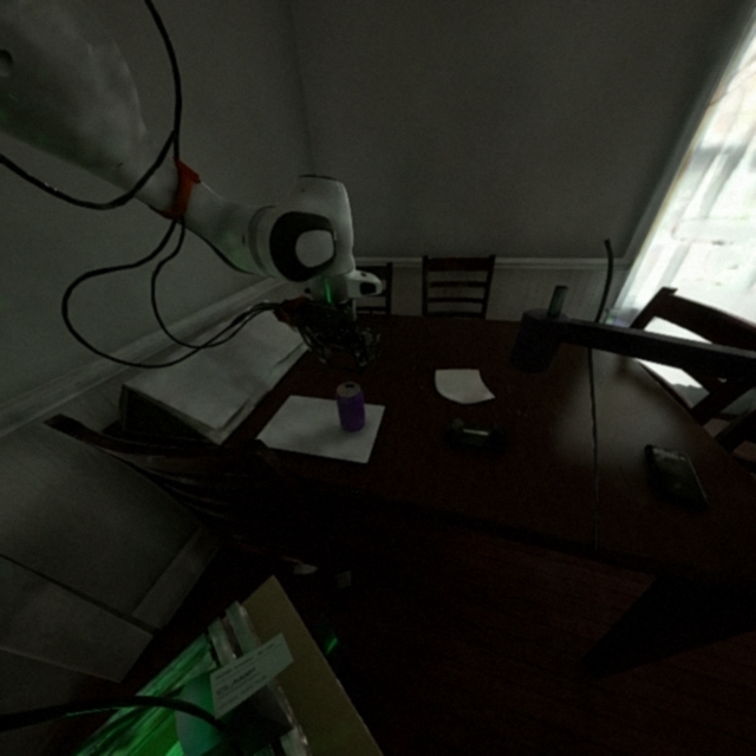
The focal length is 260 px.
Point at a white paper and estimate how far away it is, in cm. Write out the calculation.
Location: (464, 388)
Edge pixels: (436, 386), (486, 386)
Size in pixels = 486 - 436 = 50 px
Real size ≈ 15.2 cm
Distance from the camera = focal length × real size / size in pixels = 260 × 15.2 / 50 = 79.0 cm
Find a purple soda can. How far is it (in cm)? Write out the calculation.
Location: (347, 410)
Edge pixels: (348, 381), (353, 432)
Size in pixels = √((353 - 348)² + (432 - 381)²) = 51 px
Real size ≈ 12.5 cm
Distance from the camera = focal length × real size / size in pixels = 260 × 12.5 / 51 = 63.7 cm
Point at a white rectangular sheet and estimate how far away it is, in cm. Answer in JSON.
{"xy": [320, 429], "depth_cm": 68.7}
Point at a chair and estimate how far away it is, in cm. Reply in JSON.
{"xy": [258, 526], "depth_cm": 81.0}
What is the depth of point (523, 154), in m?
1.326
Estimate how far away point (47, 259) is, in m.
0.608
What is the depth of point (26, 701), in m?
0.829
